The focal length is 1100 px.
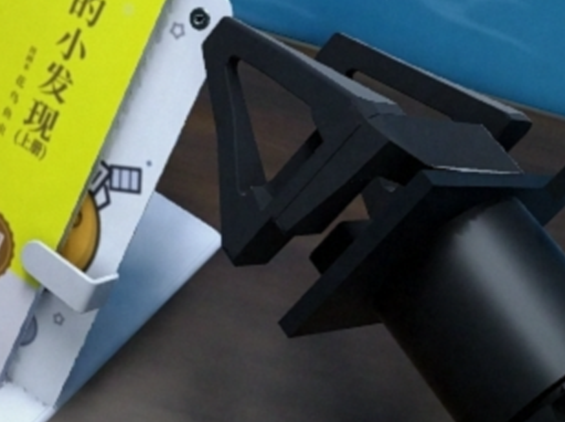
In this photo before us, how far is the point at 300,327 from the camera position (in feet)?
1.054

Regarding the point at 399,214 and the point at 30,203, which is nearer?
the point at 399,214

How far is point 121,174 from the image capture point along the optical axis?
1.451 feet

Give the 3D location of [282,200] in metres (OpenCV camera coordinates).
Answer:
(0.000, -0.003, 0.320)

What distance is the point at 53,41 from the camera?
17.19 inches

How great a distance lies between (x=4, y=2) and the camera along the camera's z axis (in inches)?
17.38

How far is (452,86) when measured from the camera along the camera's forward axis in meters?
0.382

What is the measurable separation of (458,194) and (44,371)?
23.3 cm

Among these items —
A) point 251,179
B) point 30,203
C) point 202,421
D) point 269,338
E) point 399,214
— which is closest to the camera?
point 399,214

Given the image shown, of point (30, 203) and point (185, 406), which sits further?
point (185, 406)

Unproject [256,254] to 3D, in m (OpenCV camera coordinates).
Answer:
(-0.008, 0.013, 0.338)

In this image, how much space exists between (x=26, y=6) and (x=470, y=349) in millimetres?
234

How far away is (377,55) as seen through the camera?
1.303ft

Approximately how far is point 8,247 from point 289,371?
141 millimetres

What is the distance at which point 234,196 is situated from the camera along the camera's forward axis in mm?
337

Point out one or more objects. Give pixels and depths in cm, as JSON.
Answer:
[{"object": "white folding book stand", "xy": [86, 284], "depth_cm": 43.9}]

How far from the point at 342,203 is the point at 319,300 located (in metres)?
0.031

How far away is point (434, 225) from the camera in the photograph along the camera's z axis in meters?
0.318
